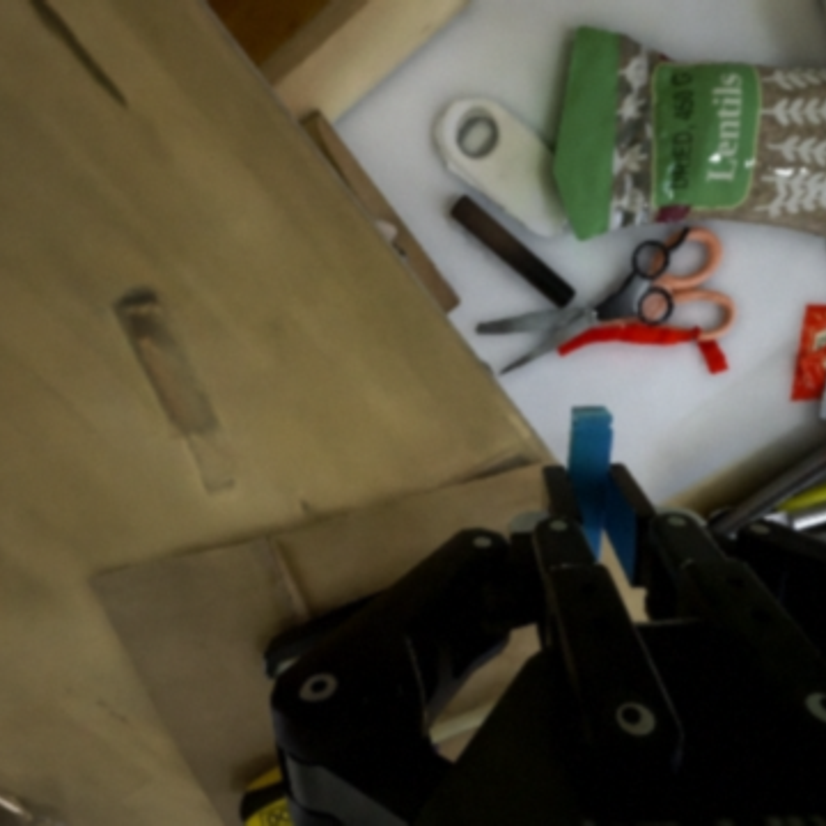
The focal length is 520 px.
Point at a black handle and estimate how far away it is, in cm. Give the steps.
Location: (464, 209)
Endpoints: (456, 203), (569, 302)
Apparent span = √((569 − 456)² + (302 − 203)²) = 150 px
True span ≈ 10.4 cm
Depth = focal length × true span / apparent span = 520 × 10.4 / 150 = 36.1 cm
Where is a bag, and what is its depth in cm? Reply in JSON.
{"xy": [620, 131], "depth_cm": 34.4}
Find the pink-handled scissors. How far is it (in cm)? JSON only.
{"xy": [643, 336], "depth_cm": 39.5}
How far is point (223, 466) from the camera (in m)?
0.22
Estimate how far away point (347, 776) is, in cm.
7.4
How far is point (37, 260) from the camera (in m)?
0.19
